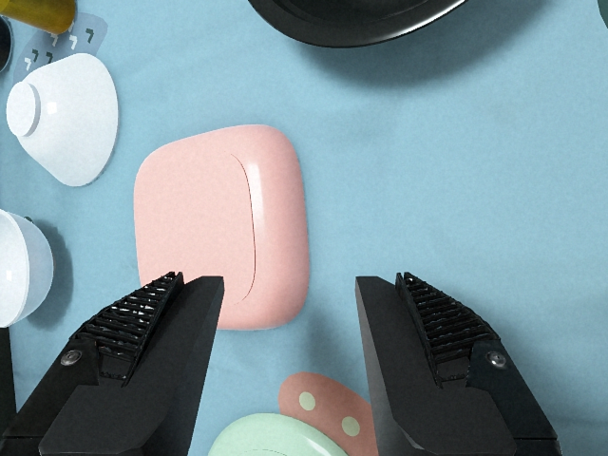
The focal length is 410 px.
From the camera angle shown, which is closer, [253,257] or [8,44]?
[253,257]

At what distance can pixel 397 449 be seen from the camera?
101mm

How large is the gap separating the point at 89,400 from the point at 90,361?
0.01m

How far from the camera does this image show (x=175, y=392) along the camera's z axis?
10.8 cm

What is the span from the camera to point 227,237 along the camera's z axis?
0.24m

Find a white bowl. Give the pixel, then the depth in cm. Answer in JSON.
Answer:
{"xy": [77, 110], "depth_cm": 30.9}

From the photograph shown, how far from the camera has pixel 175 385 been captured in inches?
4.32

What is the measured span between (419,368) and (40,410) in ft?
0.33

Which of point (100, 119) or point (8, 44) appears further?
point (8, 44)

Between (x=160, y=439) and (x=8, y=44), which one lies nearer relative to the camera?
(x=160, y=439)

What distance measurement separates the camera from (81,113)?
0.31 metres

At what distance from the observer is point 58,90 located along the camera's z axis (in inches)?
12.03

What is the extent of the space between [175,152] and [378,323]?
179 millimetres

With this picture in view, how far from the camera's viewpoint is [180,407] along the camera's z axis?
0.370 ft

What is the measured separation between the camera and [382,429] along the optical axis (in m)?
0.11

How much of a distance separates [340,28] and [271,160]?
7.8cm

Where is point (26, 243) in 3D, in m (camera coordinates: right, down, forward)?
(-0.219, 0.012, 0.326)

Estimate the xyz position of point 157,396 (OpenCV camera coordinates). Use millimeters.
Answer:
(-37, 43, 105)
